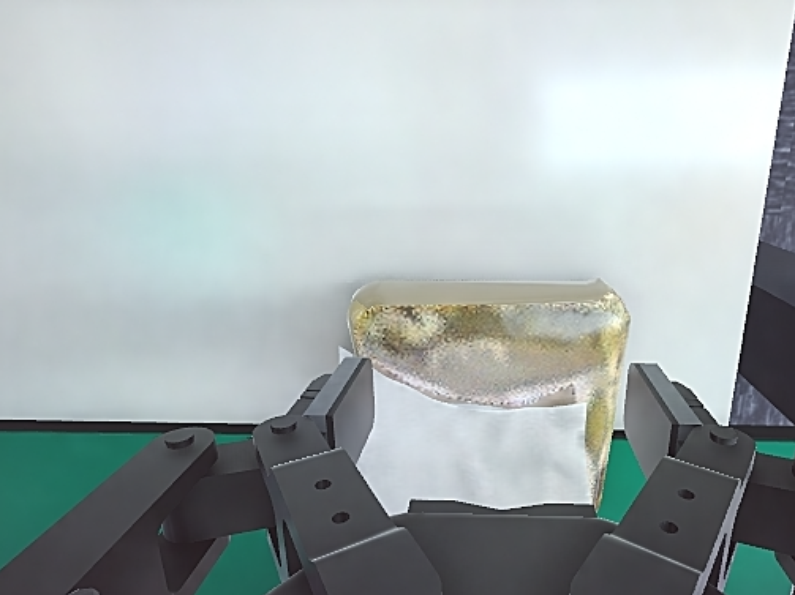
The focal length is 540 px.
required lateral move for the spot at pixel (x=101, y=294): left
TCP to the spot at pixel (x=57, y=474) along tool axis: 113 mm
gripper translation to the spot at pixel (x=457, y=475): 18 mm to the left; 80 mm down; 73 mm forward
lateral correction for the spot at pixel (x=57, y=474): left
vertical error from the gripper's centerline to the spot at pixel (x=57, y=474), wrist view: 111 mm down
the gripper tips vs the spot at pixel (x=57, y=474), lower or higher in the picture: higher
